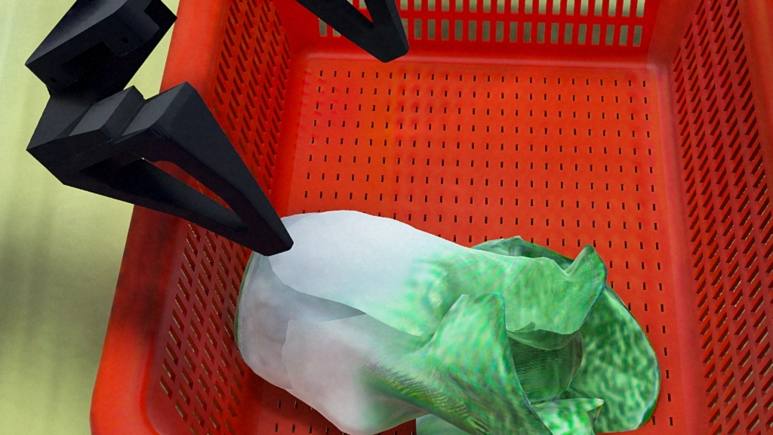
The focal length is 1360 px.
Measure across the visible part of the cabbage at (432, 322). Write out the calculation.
Physical span: about 17.2 cm
Opposite edges: (234, 322), (638, 322)
Apparent span = 638 - 234 = 404 px
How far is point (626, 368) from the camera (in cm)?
58.5
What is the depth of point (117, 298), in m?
0.51
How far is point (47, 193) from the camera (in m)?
0.68
